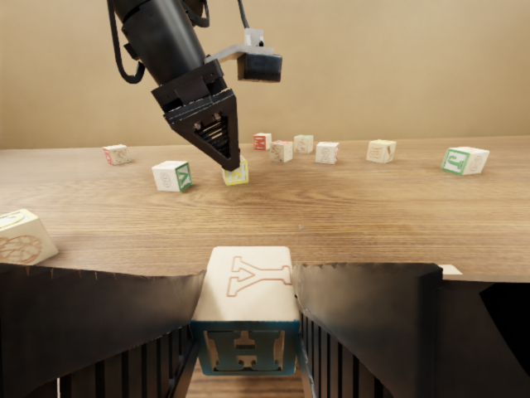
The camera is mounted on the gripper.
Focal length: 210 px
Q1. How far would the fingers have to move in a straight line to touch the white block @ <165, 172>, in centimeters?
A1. 20.6 cm

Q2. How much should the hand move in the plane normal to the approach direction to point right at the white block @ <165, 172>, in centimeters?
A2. 10.9 cm left, then 5.7 cm up

